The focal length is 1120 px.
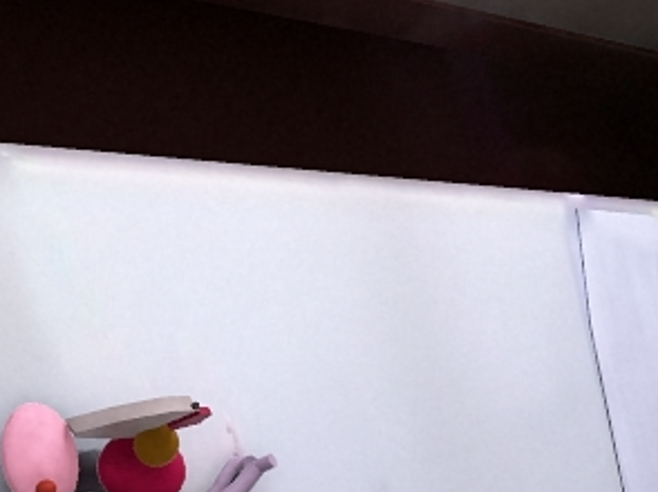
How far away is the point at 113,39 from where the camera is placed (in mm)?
1670

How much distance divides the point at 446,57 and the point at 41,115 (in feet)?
2.990

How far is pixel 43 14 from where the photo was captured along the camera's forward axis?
1.604 m

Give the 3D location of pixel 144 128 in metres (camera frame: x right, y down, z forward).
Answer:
(-0.272, -0.173, 1.642)

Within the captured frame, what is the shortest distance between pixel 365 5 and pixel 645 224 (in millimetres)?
1101

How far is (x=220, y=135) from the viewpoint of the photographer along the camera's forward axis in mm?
1733

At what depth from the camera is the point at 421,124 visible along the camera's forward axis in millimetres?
2057

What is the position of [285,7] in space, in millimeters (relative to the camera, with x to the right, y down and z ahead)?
(-76, -398, 1905)

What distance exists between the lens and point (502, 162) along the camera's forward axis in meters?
2.166

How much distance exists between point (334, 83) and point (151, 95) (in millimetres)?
390

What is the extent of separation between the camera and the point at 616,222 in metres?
0.930

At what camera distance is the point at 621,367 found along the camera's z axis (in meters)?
0.860

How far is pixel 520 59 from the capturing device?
231.8cm
